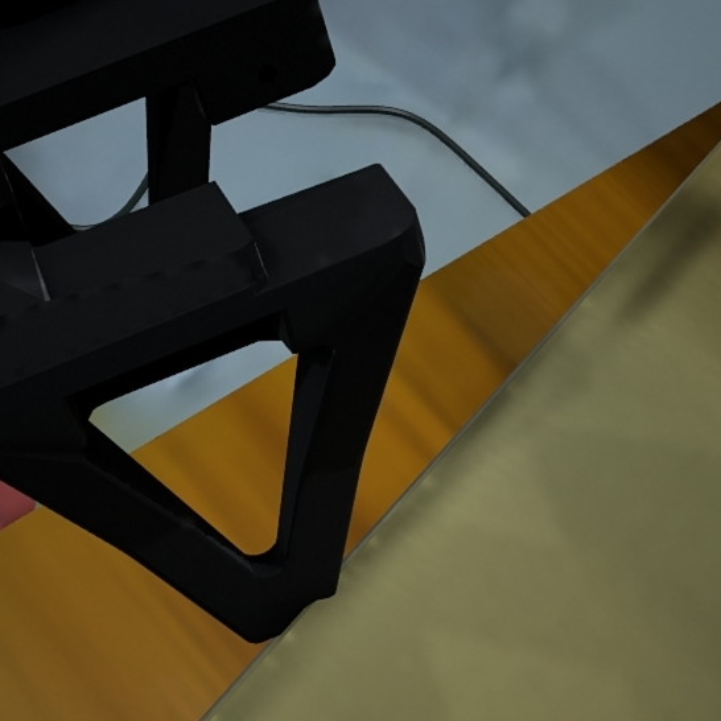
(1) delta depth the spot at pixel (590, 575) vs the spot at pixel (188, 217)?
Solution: 7cm
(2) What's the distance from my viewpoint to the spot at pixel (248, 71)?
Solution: 23cm
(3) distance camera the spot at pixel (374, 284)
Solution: 24cm
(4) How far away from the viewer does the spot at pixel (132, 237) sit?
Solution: 24cm
